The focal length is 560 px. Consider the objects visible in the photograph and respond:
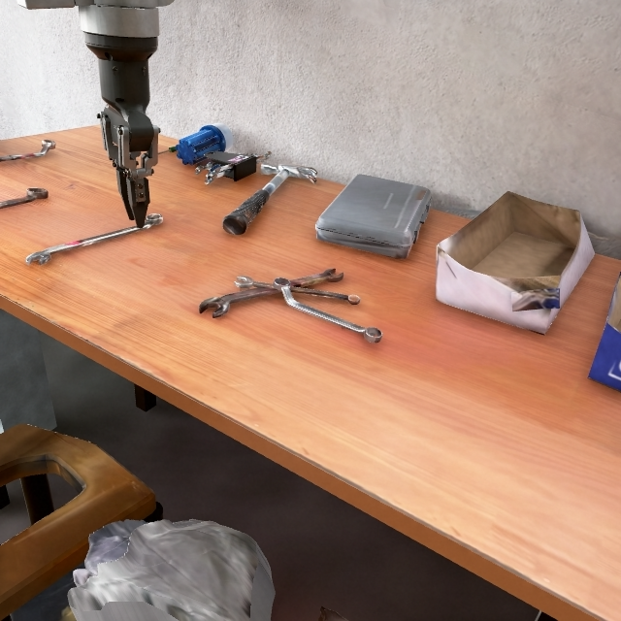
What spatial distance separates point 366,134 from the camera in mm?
962

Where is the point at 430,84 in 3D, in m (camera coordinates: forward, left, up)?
(0.872, -0.186, 0.350)

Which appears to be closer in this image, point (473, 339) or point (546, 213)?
point (473, 339)

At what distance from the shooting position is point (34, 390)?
1.349 meters

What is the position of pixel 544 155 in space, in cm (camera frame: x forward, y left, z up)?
(82.0, -34.2, 22.6)

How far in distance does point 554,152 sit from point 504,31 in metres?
0.184

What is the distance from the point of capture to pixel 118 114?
58.0cm

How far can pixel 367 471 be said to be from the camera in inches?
15.98

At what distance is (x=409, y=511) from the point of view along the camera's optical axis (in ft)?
1.237

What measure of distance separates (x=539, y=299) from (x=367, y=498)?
29.7cm

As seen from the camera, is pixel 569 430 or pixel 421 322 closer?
pixel 569 430

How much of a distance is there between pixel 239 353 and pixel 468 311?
26.8 centimetres

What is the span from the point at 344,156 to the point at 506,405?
634 mm

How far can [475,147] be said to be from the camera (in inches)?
34.25

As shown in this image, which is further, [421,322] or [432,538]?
[421,322]

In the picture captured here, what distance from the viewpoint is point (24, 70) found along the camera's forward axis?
1401mm

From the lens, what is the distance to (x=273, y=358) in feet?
1.699

